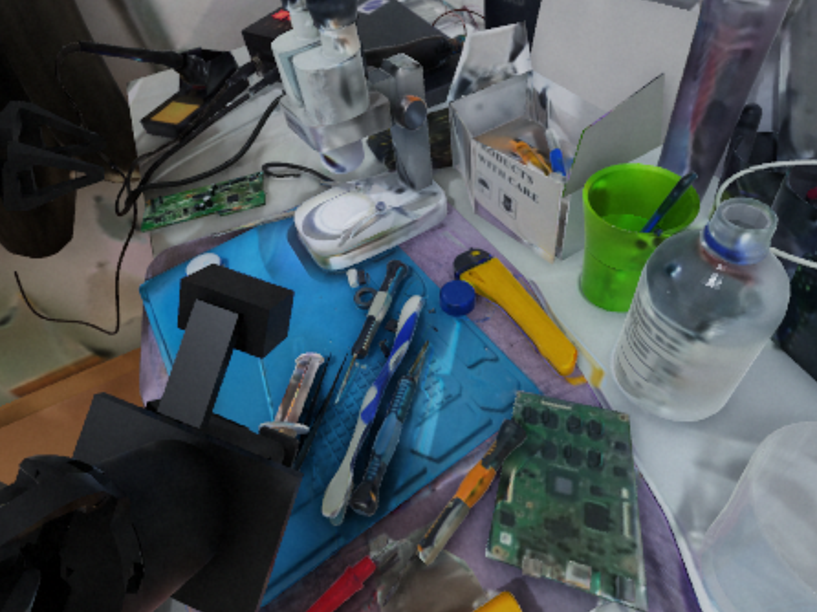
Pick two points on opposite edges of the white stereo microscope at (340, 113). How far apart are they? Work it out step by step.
Real size ≈ 12.1 cm
Edge pixels: (288, 123), (424, 98)
Size in pixels = √((424 - 288)² + (123 - 98)²) = 138 px
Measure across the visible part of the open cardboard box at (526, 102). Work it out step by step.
Real size ≈ 20.8 cm
Edge pixels: (452, 81), (664, 141)
Size in pixels = √((664 - 452)² + (141 - 81)²) = 220 px
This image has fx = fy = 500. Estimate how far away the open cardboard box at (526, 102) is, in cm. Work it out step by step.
Distance = focal length × real size / size in pixels = 500 × 20.8 / 220 = 47.3 cm
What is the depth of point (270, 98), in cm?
74.3
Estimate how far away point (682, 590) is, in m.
0.278
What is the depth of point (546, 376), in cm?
37.6
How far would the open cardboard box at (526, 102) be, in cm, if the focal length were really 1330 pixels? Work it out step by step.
Distance = focal length × real size / size in pixels = 1330 × 20.8 / 220 = 125.7 cm
